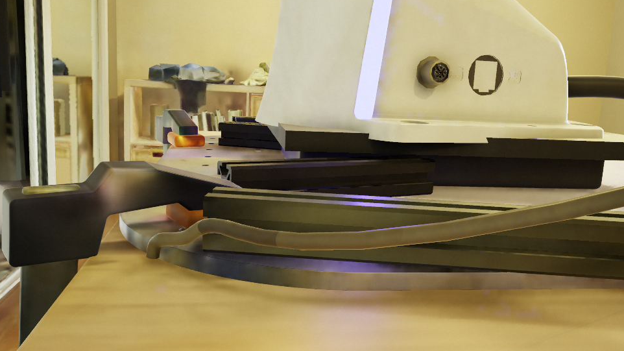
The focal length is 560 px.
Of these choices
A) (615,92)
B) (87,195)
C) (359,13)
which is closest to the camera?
(87,195)

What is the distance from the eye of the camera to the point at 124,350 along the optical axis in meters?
0.138

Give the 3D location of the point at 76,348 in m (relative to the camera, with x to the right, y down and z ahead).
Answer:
(-0.058, 0.043, 0.137)

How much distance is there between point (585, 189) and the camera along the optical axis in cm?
35.5

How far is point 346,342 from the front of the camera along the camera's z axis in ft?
0.481

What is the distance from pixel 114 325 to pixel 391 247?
91 millimetres

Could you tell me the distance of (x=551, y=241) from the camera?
7.54 inches

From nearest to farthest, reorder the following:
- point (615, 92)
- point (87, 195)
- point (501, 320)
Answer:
point (501, 320), point (87, 195), point (615, 92)

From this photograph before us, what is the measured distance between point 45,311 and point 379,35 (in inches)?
8.13

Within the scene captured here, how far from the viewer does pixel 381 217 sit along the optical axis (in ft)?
0.617

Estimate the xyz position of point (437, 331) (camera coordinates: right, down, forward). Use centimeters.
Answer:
(3.5, 4.4, 15.6)

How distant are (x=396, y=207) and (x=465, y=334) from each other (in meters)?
0.050

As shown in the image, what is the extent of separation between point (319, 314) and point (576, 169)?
0.252m

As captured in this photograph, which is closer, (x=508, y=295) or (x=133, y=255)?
(x=508, y=295)

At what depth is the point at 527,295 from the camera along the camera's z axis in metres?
0.186

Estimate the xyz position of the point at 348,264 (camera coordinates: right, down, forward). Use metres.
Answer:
(0.012, 0.030, 0.190)

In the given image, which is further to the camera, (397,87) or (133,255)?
(397,87)

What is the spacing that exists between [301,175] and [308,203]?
0.275 feet

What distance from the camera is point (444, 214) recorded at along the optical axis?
187 mm

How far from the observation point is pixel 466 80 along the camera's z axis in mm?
325

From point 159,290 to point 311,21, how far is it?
202 millimetres

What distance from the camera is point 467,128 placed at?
0.304 m

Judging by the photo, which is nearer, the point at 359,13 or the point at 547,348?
the point at 547,348
